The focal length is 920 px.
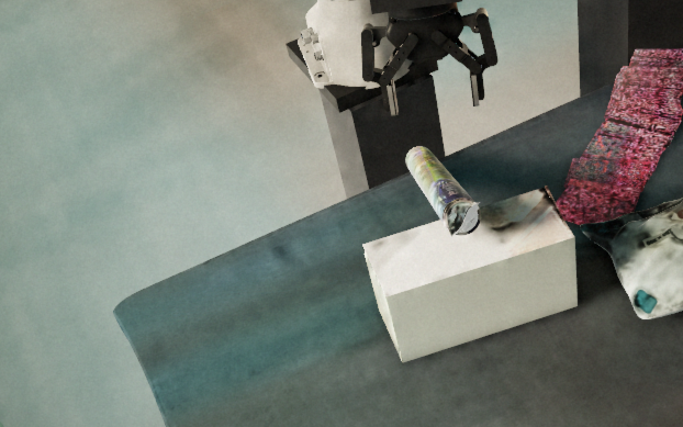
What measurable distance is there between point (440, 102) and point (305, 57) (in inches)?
46.85

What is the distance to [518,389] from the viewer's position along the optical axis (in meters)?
0.937

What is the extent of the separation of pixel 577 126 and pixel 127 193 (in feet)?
5.286

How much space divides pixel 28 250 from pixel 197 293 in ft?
4.842

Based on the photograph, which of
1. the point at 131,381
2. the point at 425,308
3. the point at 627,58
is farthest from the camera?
the point at 131,381

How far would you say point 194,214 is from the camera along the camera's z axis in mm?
2430

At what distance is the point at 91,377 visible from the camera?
6.784 feet

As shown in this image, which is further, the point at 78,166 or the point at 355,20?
the point at 78,166

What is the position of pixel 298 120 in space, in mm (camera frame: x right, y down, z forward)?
(-126, -271, 2662)

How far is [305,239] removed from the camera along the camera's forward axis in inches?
46.05

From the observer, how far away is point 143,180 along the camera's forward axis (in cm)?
259.0

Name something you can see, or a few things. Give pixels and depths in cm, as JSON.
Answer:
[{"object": "pink mottled strip", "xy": [618, 169], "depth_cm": 114.5}, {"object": "white box", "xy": [423, 261], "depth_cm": 95.1}]

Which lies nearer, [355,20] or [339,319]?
[339,319]

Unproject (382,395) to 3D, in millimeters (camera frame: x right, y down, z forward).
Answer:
(43, 192, 964)

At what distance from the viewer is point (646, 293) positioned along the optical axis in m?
0.960

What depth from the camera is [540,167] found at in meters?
1.185

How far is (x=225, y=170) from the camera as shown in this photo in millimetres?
2548

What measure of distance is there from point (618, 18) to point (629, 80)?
286 mm
